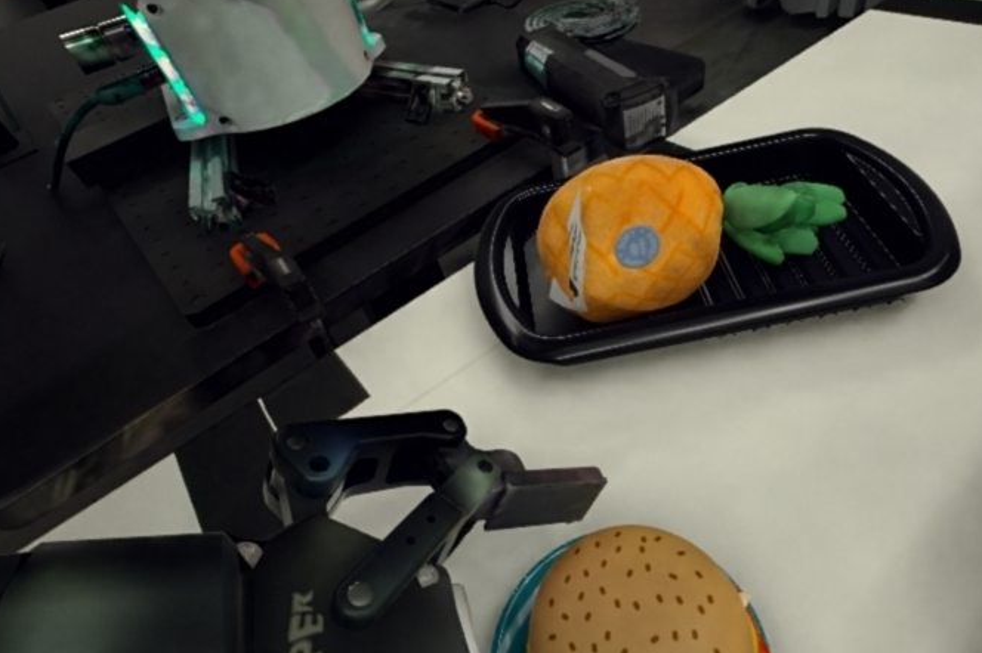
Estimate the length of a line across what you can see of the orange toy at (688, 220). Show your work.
Actual size ≈ 6.4 cm
Edges: (670, 158), (706, 278)
Size in the image = √((706 - 670)² + (278 - 158)²) = 125 px
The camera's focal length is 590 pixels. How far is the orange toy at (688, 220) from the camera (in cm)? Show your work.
Distance = focal length · actual size / size in the image = 590 · 6.4 / 125 = 30.2 cm
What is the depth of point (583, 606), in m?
0.170
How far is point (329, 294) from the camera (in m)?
0.389
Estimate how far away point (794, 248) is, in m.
0.322
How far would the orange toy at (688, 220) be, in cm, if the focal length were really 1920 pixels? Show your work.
Distance = focal length · actual size / size in the image = 1920 · 6.4 / 125 = 98.3 cm
